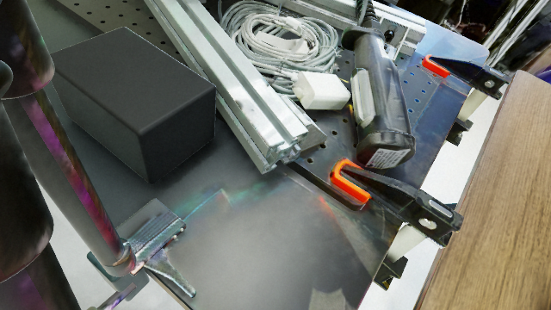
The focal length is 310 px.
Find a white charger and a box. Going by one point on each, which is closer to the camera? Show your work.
White charger: pixel (314, 96), depth: about 30.6 cm
Box: pixel (115, 92), depth: about 23.1 cm
Depths: 23.1 < 30.6
Closer: box
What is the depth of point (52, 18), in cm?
38.7
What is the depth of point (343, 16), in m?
0.454
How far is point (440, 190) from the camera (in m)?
1.330
